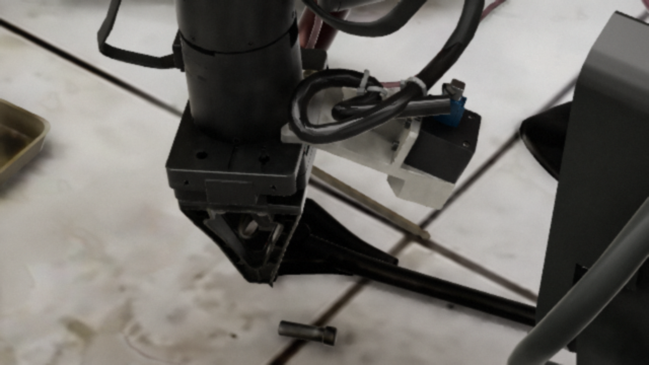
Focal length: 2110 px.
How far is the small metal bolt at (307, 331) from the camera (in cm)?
114.4
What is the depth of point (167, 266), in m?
1.189
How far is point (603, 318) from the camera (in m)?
0.617
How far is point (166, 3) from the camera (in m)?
1.372
